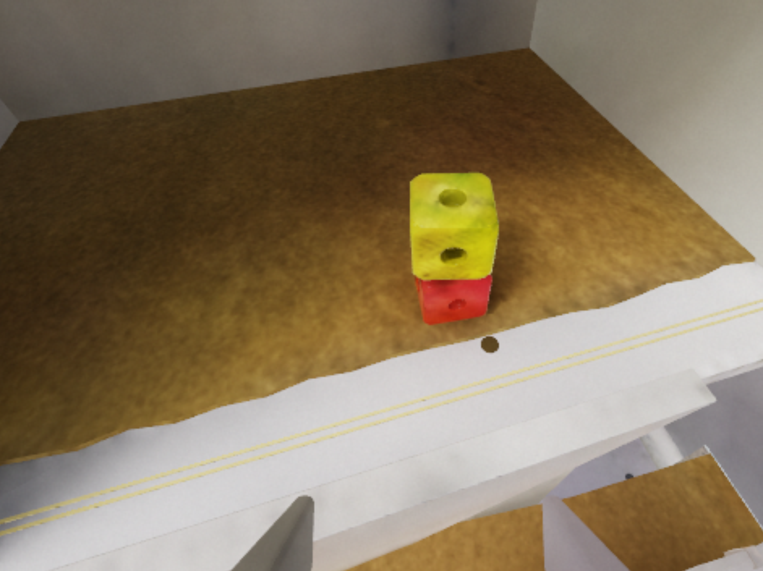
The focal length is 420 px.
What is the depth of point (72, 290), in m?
0.236
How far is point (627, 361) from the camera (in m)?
0.204
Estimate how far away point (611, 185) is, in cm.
29.0
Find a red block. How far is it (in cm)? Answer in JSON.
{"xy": [457, 293], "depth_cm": 19.8}
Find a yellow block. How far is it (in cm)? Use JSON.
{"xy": [462, 243], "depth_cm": 17.4}
